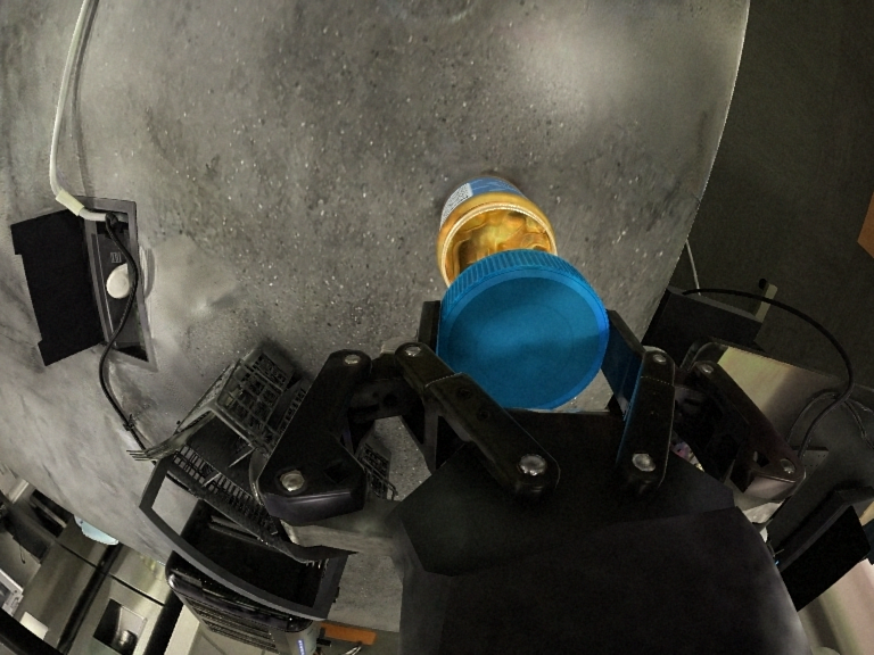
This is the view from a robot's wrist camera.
Could you tell me how far to the left or right the dark grey utensil basket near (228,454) is from the fingers? No need to be exact.
Probably 25 cm to the left.
If the hand keeps moving straight where it points, how far until the fingertips are level with the table fork near (176,439)? No need to be exact.
Still 4 cm.
In the image from the wrist camera, what shift lines the gripper up on the table fork near (176,439)? No need to be exact.
You'd go 27 cm to the left and 15 cm down.
Advance the TCP 20 cm along its approach direction: would it remain short of the dark grey utensil basket? (Y/N)
N.
